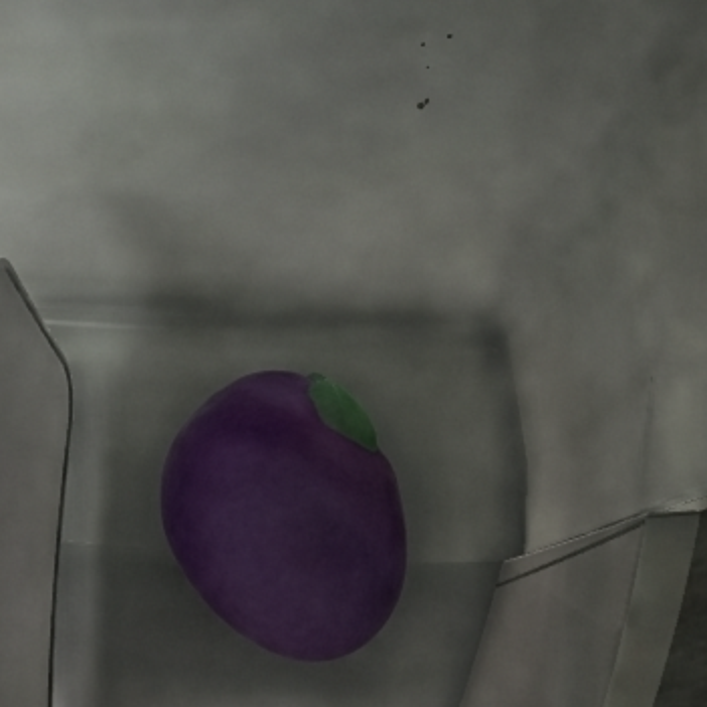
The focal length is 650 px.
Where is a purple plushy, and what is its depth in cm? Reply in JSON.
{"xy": [301, 456], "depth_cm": 14.7}
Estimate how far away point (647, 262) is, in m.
0.138
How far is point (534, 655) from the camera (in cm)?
14.7
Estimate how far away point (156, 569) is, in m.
0.194
